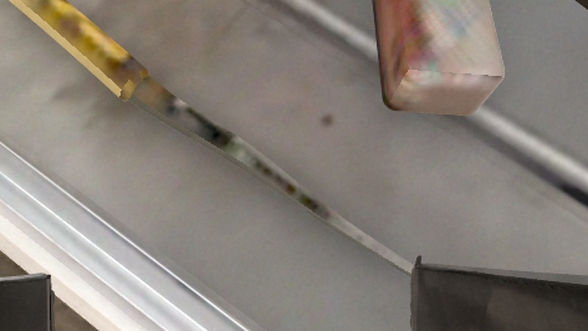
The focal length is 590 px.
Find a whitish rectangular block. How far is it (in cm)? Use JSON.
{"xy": [439, 64], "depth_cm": 18.4}
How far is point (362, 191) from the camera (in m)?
0.191
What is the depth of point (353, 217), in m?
0.187
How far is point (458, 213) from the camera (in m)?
0.190
